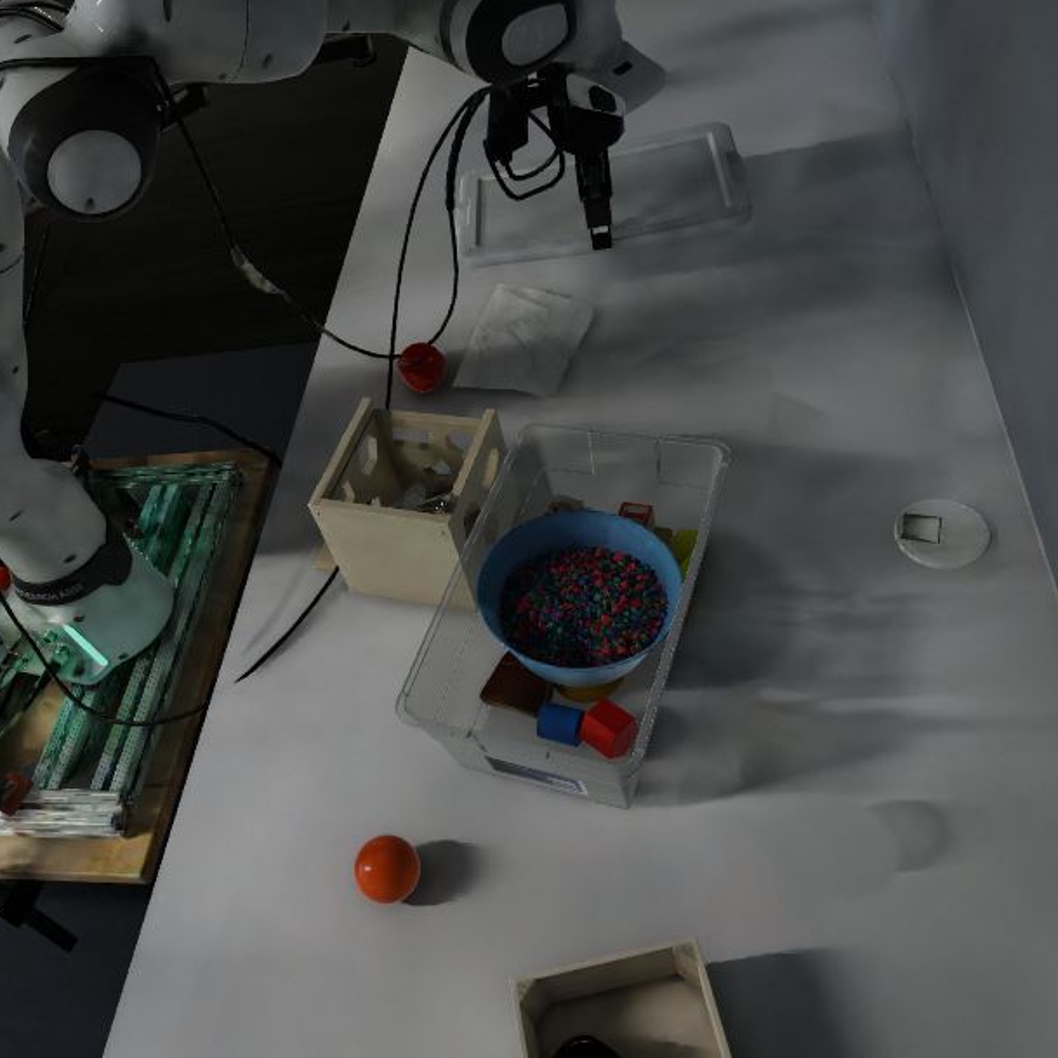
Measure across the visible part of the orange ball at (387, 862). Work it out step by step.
True size: about 5.1 cm
Opposite edges: (387, 834), (387, 903)
Size in pixels = 903 - 834 = 69 px
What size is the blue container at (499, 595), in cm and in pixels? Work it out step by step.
True size: about 16.6 cm
Opposite edges: (516, 654), (644, 526)
Size in pixels = sqrt((644 - 516)^2 + (654 - 526)^2) = 181 px
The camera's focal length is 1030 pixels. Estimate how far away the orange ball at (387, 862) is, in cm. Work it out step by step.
Depth = focal length * true size / size in pixels = 1030 * 5.1 / 69 = 76.1 cm
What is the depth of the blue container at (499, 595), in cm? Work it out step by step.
Depth = focal length * true size / size in pixels = 1030 * 16.6 / 181 = 94.5 cm
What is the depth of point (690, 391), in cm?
112.0
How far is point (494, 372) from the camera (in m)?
1.205
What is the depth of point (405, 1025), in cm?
76.1
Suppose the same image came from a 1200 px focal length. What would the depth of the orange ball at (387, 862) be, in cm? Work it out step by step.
Depth = focal length * true size / size in pixels = 1200 * 5.1 / 69 = 88.7 cm
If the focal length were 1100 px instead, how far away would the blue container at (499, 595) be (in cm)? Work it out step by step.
Depth = focal length * true size / size in pixels = 1100 * 16.6 / 181 = 100.9 cm
